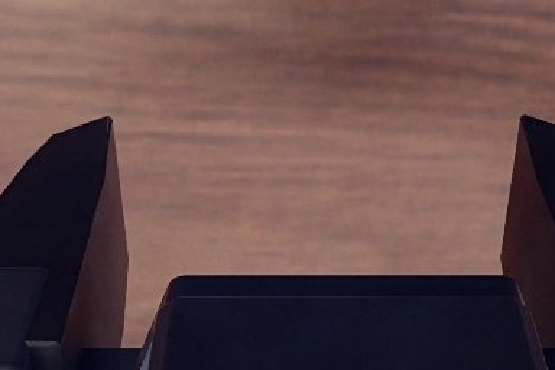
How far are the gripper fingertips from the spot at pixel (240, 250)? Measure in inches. 4.1
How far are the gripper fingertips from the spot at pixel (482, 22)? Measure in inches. 3.8
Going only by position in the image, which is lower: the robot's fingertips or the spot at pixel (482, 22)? the robot's fingertips
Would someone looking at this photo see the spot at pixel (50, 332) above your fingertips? no
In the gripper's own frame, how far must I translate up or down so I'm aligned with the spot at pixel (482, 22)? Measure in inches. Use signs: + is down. 0.7
